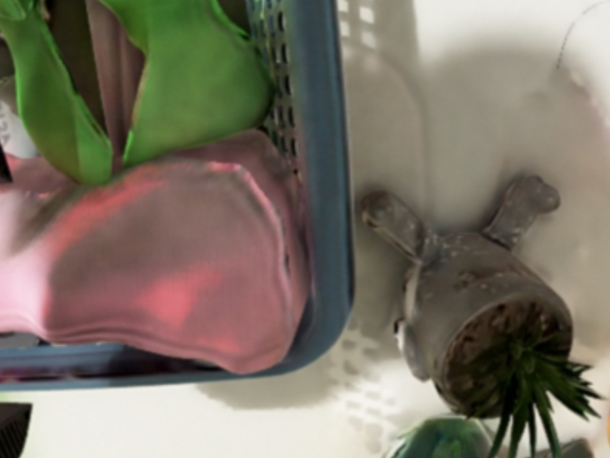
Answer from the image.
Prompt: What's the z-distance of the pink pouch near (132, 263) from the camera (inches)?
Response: Around 6.0 inches.

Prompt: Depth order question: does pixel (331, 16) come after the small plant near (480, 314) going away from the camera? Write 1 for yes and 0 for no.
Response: 0

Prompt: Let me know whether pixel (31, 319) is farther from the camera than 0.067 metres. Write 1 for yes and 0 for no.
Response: 1

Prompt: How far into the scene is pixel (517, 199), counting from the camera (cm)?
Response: Somewhere near 22.6 centimetres.

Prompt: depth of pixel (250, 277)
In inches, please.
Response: 6.0 inches from the camera.

